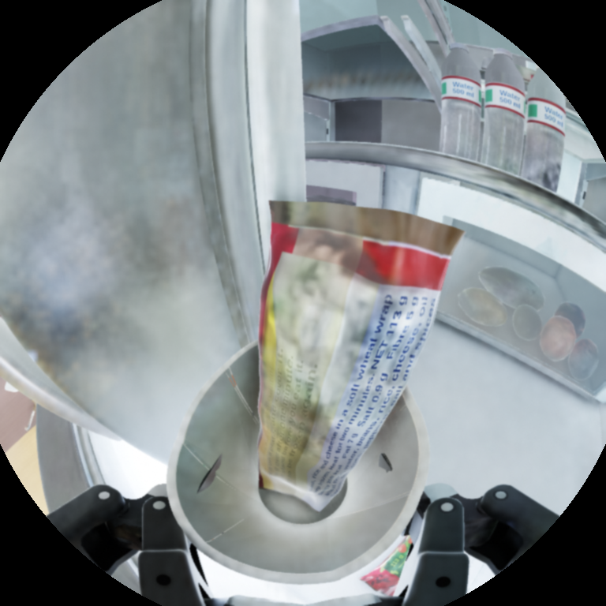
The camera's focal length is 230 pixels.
Q: What's the camera's distance to the water bottle at (503, 147)? Use inches. Round it.
A: Around 7in
Q: If I'm looking through this camera, how far away is the snack packet at (352, 282)? Use inches. Round it.
A: Around 3in
Q: How far is the point at (386, 336) located from the water bottle at (503, 147)? Use inches. Round it.
A: Around 13in
